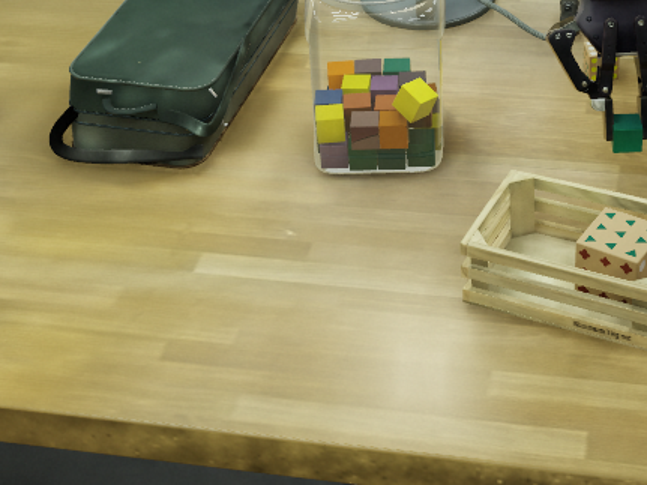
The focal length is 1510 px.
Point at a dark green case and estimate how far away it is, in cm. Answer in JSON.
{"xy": [209, 45], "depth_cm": 142.0}
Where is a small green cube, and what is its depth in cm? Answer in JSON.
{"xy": [622, 135], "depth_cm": 131.7}
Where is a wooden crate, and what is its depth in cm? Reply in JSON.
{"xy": [494, 272], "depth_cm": 118.2}
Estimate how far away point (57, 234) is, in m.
1.319
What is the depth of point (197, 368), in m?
1.164
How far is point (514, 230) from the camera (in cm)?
127.0
